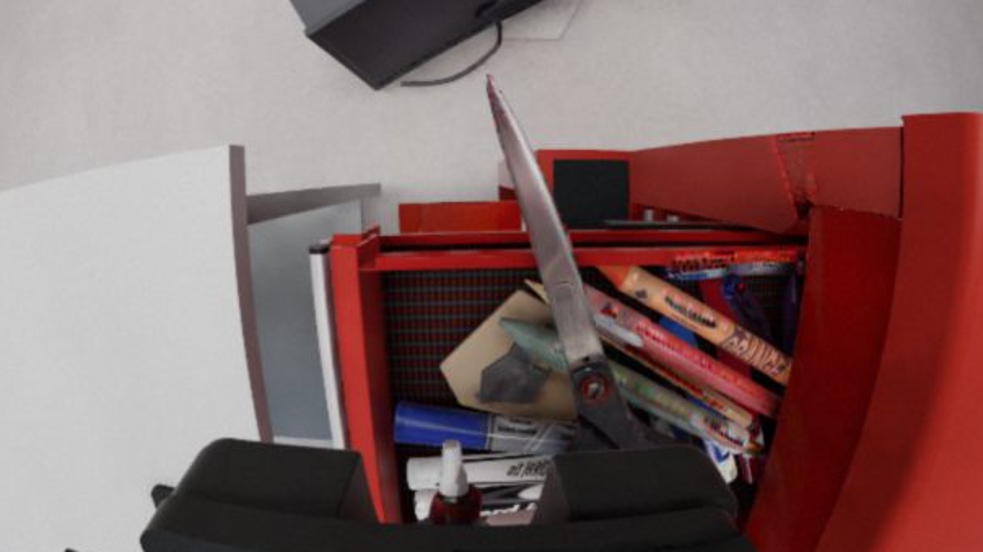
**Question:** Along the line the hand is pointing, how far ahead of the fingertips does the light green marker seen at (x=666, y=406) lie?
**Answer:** 4.0 centimetres

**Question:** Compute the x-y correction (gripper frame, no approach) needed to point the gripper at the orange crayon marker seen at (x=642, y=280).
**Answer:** 7.1 centimetres to the right / 7.1 centimetres up

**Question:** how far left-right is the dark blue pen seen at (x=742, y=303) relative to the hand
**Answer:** 11.5 centimetres to the right

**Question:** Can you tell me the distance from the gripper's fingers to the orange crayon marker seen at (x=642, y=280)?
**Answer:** 11.2 centimetres

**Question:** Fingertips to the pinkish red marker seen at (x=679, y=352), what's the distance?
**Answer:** 10.7 centimetres

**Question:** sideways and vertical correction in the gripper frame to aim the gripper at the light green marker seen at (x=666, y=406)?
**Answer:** 8.7 centimetres to the right / 2.0 centimetres up

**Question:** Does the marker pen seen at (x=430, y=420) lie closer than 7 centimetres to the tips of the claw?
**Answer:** yes

